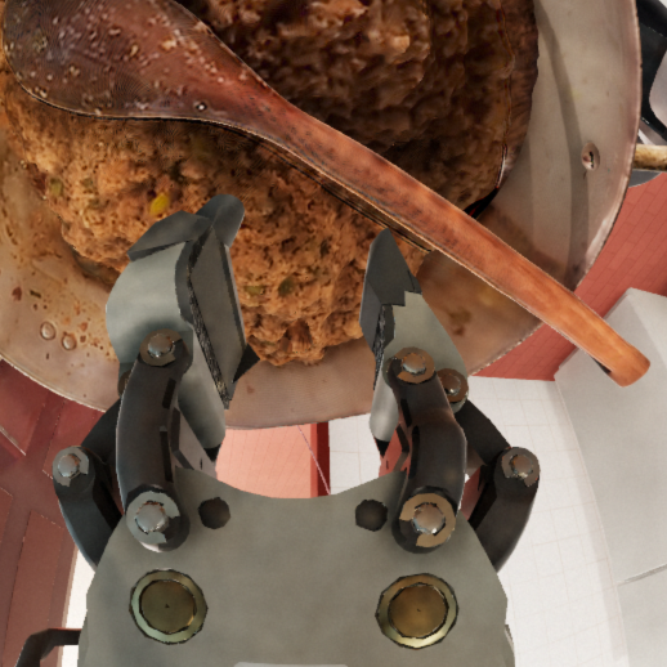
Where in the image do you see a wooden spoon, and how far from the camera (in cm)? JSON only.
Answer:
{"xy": [71, 44], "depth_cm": 11.1}

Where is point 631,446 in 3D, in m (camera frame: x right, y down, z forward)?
(1.243, 0.513, 1.423)

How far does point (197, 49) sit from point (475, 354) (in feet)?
0.635

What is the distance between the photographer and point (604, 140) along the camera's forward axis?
12.8 cm

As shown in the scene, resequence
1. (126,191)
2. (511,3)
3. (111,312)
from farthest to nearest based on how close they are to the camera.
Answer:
(126,191)
(511,3)
(111,312)

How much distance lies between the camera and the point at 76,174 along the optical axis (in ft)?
0.581

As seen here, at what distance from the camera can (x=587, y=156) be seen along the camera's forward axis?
0.455 feet

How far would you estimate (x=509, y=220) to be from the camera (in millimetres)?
215

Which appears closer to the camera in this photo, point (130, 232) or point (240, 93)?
point (240, 93)

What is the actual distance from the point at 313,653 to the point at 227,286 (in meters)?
0.087

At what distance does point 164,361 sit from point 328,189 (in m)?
0.167

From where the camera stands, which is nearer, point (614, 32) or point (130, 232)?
point (614, 32)

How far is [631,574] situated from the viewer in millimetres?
1235

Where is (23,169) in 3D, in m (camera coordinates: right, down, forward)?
(-0.207, -0.103, 0.210)

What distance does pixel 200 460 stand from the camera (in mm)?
88

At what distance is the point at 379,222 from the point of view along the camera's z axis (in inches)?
9.17

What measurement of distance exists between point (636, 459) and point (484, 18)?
1.847 metres

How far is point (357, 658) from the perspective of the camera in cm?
5.1
